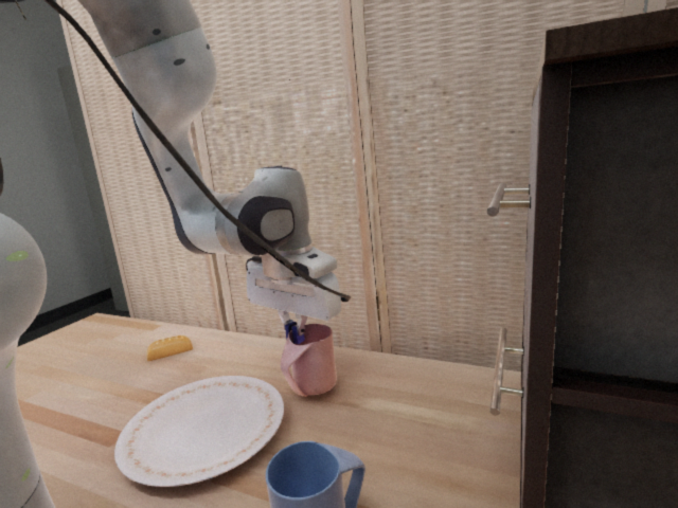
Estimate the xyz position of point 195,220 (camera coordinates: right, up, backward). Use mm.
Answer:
(-216, 50, -607)

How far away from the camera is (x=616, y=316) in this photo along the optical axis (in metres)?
0.27

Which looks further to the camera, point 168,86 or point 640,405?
point 168,86

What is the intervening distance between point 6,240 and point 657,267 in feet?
1.31

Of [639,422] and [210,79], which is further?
[210,79]

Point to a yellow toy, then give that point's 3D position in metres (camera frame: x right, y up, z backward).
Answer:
(159, 350), at (-0.401, -0.216, -0.899)

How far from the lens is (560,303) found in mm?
281

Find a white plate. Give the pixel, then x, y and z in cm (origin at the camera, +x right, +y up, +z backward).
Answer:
(175, 427), at (-26.6, -28.2, -65.5)

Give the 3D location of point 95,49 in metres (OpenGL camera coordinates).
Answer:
(-0.228, 0.192, -0.378)

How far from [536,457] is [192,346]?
80.1cm

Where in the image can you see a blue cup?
[303, 461]

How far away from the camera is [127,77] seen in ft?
1.50

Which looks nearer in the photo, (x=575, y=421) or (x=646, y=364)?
(x=646, y=364)

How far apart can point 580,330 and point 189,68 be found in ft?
1.51

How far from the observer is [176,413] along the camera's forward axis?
687 mm

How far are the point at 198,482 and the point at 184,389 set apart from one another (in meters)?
0.24

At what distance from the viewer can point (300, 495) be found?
1.553 ft

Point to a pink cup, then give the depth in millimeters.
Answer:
[316, 357], 685 millimeters

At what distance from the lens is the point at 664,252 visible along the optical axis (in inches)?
9.80

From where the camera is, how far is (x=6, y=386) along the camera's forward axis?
298 millimetres

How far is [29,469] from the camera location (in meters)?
0.33
